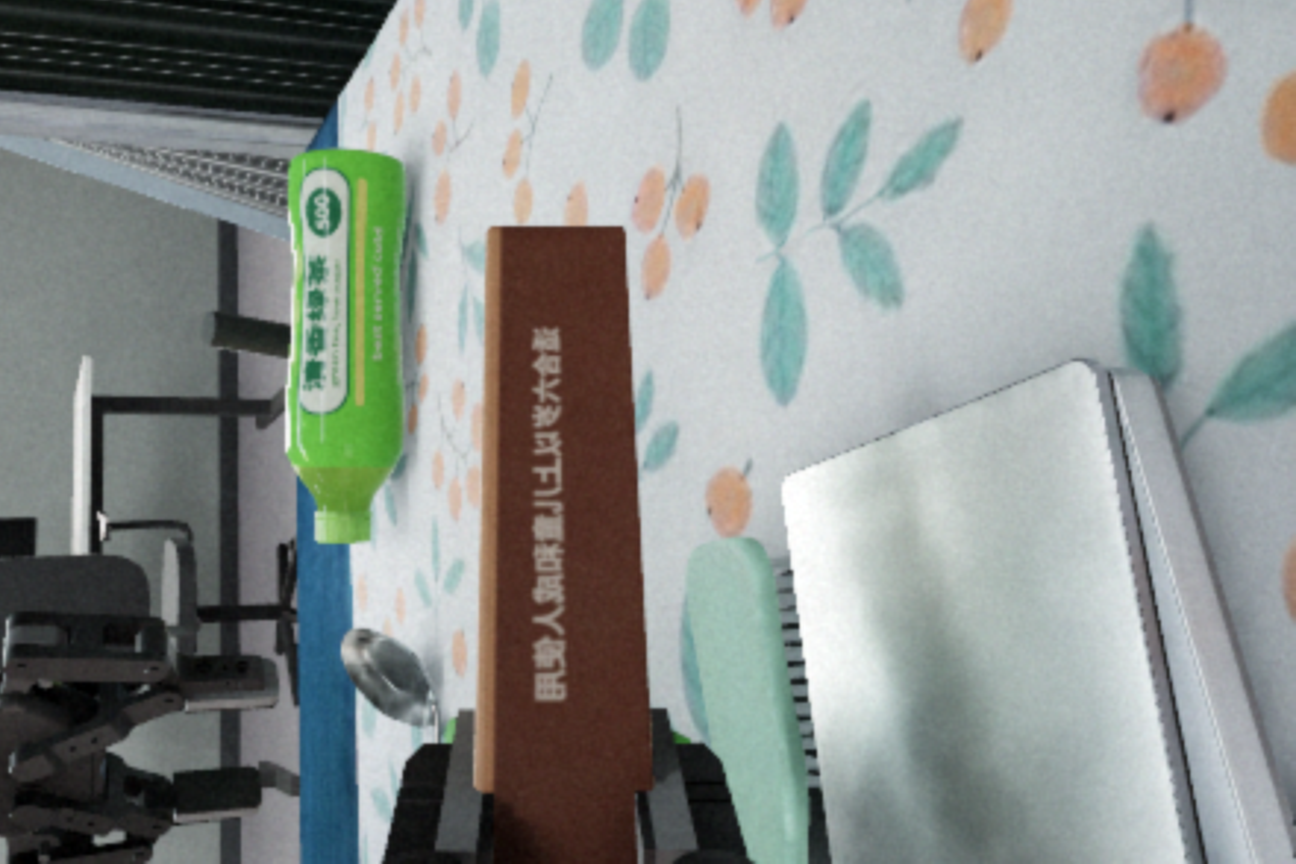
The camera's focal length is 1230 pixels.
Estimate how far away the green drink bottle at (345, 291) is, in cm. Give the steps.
Real size: about 19.2 cm
Edges: (345, 146), (345, 510)
Size in the image = 510 - 146 = 364 px
Depth = focal length * real size / size in the image = 1230 * 19.2 / 364 = 64.9 cm
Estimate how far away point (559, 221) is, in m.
0.483
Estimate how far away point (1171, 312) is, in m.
0.223
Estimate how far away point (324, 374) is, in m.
0.643
